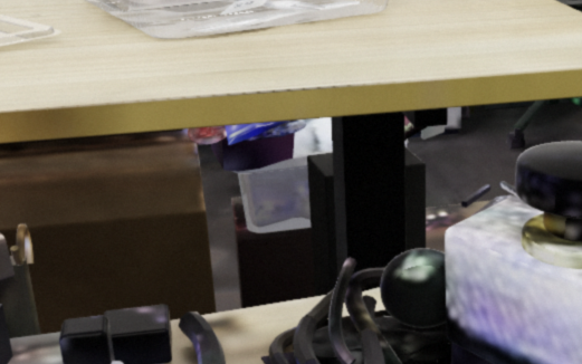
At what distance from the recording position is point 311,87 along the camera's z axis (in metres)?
0.564

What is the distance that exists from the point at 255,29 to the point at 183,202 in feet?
2.433

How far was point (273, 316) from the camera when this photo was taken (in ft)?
1.625

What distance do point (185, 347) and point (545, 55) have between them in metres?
0.311

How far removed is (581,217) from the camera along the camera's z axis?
0.337 meters

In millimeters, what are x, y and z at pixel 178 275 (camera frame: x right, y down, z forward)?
(-169, 141, 1442)

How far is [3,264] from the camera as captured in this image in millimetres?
481

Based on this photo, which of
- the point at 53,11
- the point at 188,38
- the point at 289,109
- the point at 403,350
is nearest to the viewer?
the point at 403,350

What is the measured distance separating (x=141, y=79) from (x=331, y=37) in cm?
16.1

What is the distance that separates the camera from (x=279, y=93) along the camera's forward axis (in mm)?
561

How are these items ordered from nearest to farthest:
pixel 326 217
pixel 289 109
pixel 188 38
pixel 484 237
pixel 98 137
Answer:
pixel 484 237, pixel 289 109, pixel 188 38, pixel 326 217, pixel 98 137

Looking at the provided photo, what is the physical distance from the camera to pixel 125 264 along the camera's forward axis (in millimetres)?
1426

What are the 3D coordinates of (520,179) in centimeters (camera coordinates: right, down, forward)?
(8.7, -0.1, 35.4)

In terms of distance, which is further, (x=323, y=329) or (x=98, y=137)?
(x=98, y=137)

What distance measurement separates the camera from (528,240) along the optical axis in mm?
361

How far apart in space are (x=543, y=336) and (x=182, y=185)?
119.3 cm

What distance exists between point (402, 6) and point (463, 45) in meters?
0.162

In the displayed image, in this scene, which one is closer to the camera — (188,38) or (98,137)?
(188,38)

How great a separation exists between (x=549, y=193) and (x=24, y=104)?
332 millimetres

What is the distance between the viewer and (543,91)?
581mm

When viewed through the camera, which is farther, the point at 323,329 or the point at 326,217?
the point at 326,217

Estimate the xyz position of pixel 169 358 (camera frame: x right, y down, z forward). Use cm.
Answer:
(-5.6, 8.1, 43.7)

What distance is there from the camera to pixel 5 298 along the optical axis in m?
0.492
